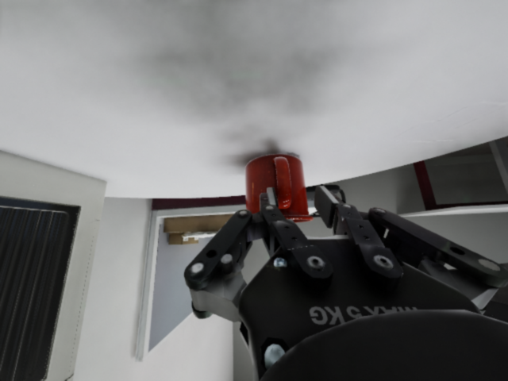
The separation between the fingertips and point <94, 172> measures 287mm.
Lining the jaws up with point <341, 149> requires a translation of 70mm right and 33mm up.
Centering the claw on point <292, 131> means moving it 0mm left and 57mm up.
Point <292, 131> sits 168mm from the camera.
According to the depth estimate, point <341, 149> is 211mm from the camera.
